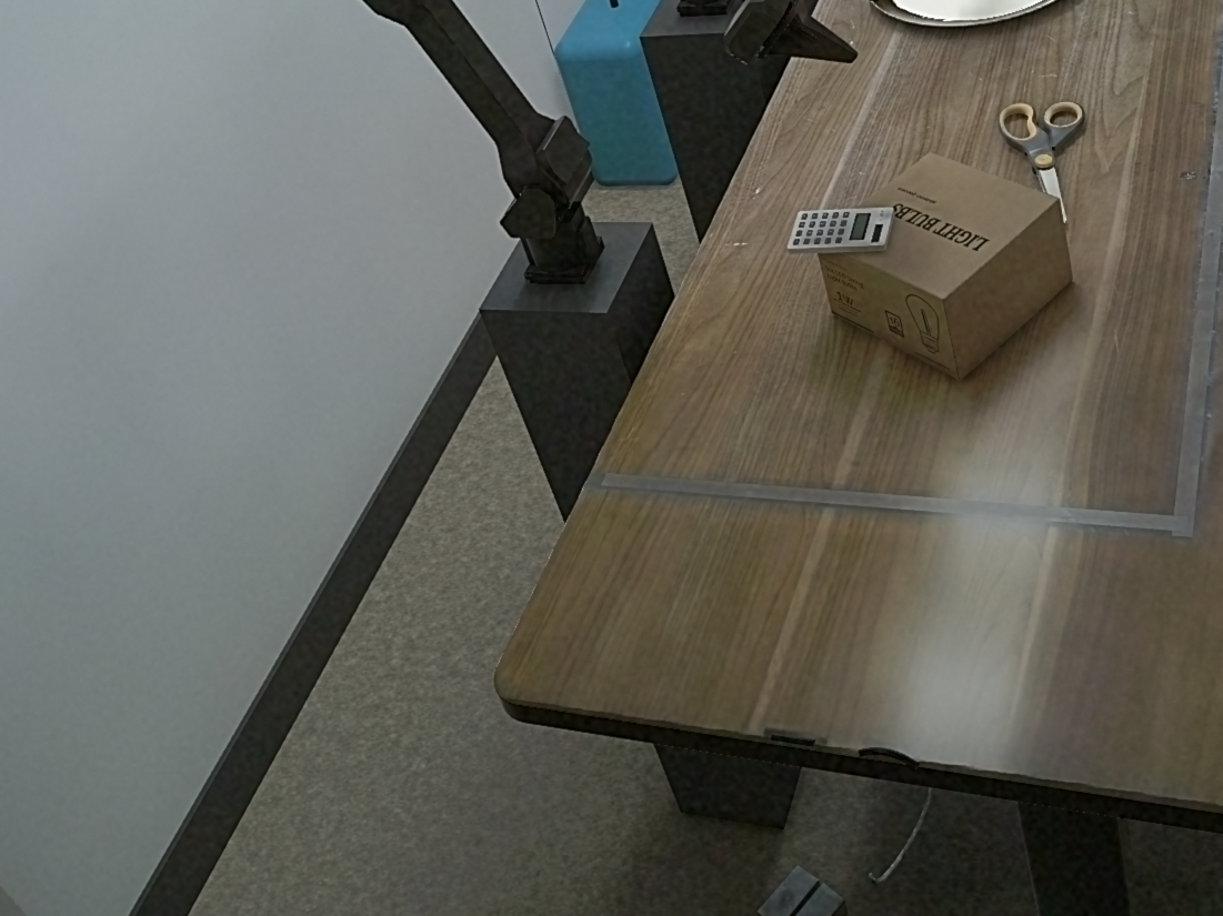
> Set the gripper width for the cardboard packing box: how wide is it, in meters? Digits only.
0.19
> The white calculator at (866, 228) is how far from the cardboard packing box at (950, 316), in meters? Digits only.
0.12
